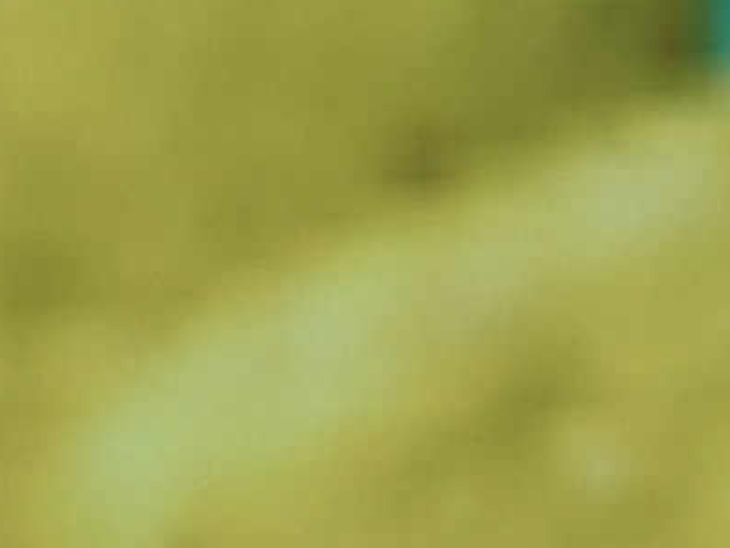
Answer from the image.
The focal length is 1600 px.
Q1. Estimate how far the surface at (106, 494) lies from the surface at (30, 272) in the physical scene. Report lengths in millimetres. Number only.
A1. 9

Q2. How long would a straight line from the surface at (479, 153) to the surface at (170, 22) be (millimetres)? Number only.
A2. 11

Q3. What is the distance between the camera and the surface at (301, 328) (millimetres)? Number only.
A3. 54

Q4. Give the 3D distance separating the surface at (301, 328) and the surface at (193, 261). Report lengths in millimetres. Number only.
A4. 4

